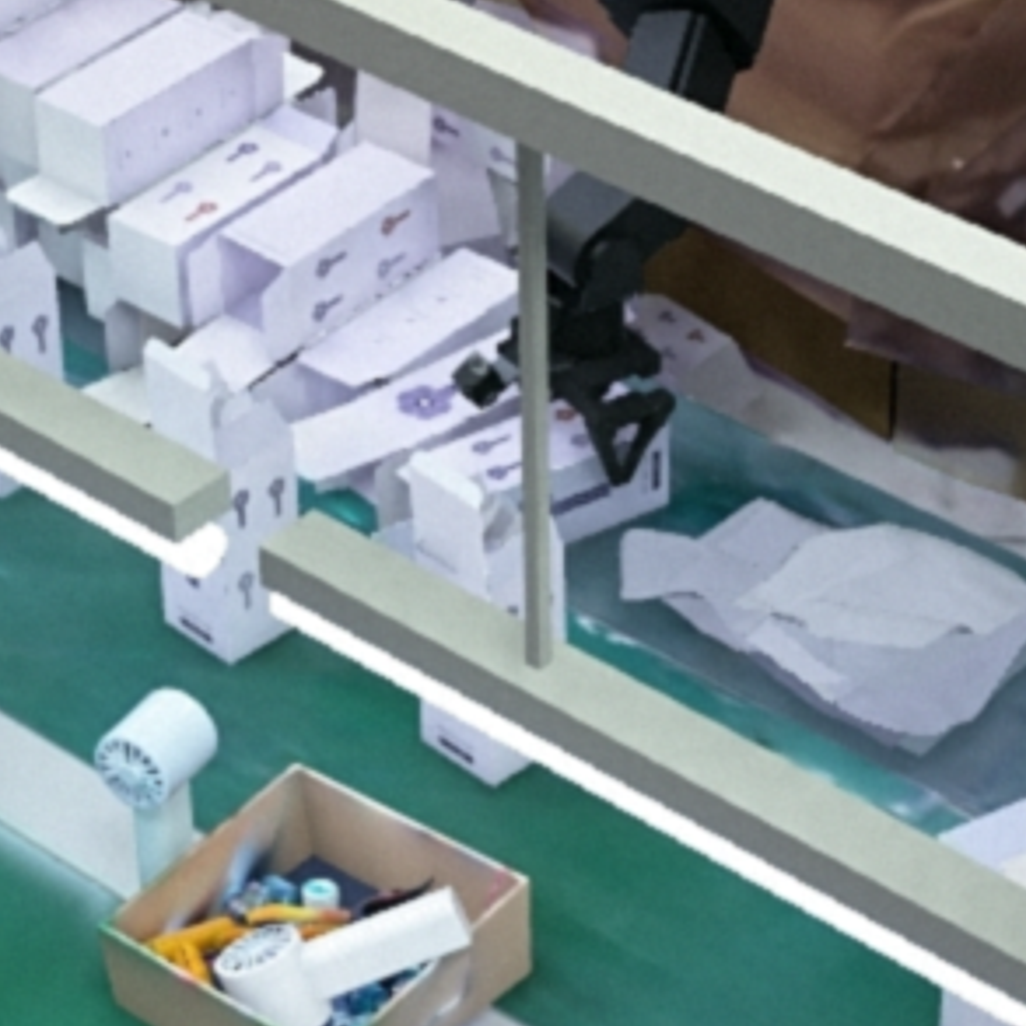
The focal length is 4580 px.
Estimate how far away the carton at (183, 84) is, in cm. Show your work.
Real span ≈ 20.0 cm
Edge pixels: (42, 169), (266, 35)
Span in the image = sqrt((266 - 42)^2 + (169 - 35)^2) = 261 px
Depth = focal length * real span / span in the image = 4580 * 20.0 / 261 = 351.0 cm
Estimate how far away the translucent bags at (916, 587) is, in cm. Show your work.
Real span ≈ 17.7 cm
Edge pixels: (777, 570), (1025, 601)
Span in the image = sqrt((1025 - 777)^2 + (601 - 570)^2) = 250 px
Depth = focal length * real span / span in the image = 4580 * 17.7 / 250 = 324.3 cm
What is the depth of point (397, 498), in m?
3.272
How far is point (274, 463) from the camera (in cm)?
312.4
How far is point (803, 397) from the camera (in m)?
4.685
